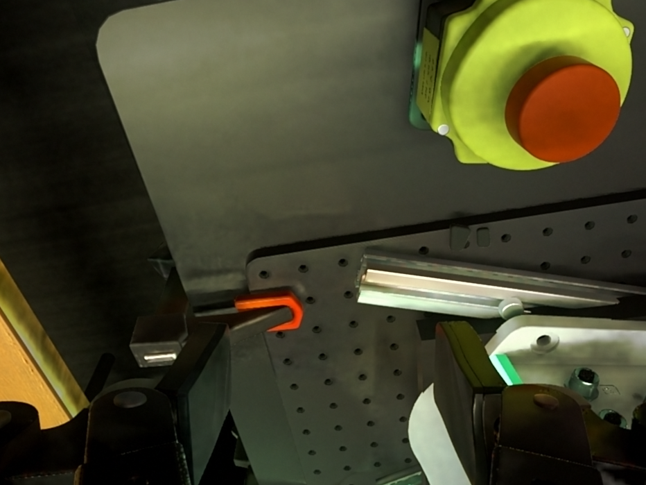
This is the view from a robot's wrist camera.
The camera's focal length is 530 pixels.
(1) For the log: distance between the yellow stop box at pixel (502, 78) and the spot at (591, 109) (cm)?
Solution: About 3.9 cm.
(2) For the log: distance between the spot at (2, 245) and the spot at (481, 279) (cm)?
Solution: About 133.1 cm.
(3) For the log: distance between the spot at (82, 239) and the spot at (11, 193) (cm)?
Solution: About 18.7 cm.
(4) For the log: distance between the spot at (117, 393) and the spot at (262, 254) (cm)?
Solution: About 24.2 cm.
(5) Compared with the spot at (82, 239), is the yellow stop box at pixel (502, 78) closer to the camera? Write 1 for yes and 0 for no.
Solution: 1
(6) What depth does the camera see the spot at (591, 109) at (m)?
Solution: About 0.200 m.
